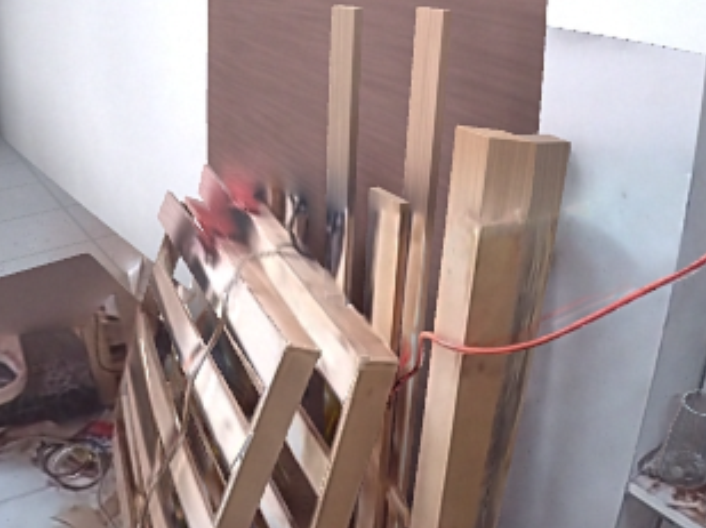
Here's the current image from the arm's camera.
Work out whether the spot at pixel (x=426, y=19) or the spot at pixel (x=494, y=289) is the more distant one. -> The spot at pixel (x=426, y=19) is deeper.
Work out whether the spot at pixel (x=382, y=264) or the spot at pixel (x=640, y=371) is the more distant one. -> The spot at pixel (x=382, y=264) is deeper.
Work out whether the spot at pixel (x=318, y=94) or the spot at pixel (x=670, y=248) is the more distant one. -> The spot at pixel (x=318, y=94) is deeper.
